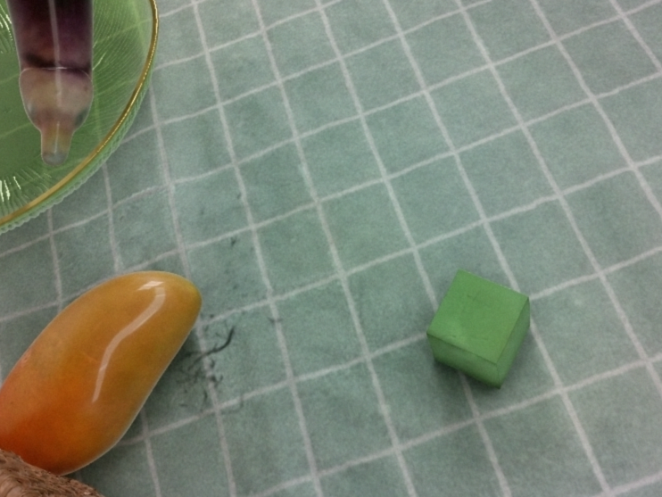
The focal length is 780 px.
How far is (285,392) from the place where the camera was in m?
0.38

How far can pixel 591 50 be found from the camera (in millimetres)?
432

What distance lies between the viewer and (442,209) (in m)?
0.41

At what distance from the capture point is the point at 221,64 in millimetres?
495

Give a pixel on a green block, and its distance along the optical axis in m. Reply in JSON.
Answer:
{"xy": [476, 336], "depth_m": 0.336}

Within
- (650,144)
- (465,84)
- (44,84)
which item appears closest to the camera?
(44,84)

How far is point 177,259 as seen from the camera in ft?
1.40

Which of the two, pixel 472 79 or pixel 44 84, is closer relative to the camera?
pixel 44 84

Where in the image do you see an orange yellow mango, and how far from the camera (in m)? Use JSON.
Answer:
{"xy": [82, 360], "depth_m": 0.352}

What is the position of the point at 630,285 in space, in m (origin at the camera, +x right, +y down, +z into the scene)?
(0.141, 0.017, 0.365)

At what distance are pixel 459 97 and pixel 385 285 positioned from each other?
0.396 ft

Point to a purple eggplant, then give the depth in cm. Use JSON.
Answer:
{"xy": [47, 60], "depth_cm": 32.1}

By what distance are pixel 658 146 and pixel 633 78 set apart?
0.149 ft

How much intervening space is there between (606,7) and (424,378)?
0.24 meters

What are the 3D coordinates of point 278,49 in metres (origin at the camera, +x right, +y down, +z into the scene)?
(-0.033, -0.125, 0.489)

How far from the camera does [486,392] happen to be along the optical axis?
0.36 meters

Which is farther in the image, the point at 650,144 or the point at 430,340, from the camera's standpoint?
the point at 650,144

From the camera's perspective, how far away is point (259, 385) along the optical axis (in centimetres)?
38.2

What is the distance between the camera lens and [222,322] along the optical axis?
40.5cm
